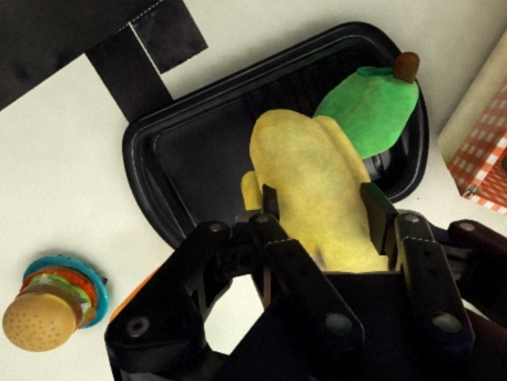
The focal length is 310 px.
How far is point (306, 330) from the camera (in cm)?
7.6
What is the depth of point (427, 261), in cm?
9.3
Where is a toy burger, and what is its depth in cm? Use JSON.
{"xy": [69, 307], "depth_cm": 30.8}
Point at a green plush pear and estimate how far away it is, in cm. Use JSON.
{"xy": [385, 114], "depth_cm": 19.7}
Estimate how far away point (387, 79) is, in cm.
19.2
